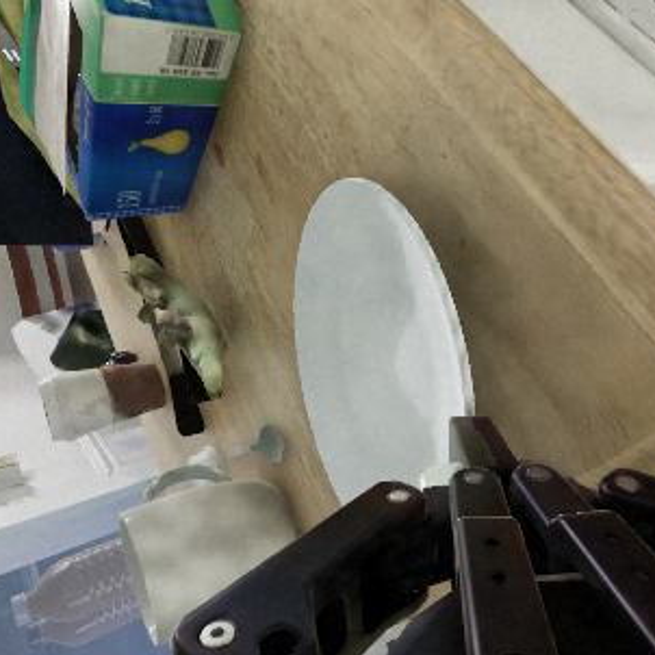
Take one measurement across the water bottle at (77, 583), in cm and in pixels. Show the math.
True span ~ 6.0 cm
Edge pixels: (67, 557), (89, 613)
Span in pixels = sqrt((89 - 67)**2 + (613 - 557)**2) = 60 px
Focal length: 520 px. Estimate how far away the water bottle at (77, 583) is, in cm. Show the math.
Distance from the camera = focal length * true span / span in pixels = 520 * 6.0 / 60 = 52.0 cm
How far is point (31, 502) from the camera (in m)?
1.10
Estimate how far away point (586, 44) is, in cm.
32.8
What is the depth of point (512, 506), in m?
0.12
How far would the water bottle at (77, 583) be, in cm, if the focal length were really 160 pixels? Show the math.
Distance from the camera = focal length * true span / span in pixels = 160 * 6.0 / 60 = 16.0 cm
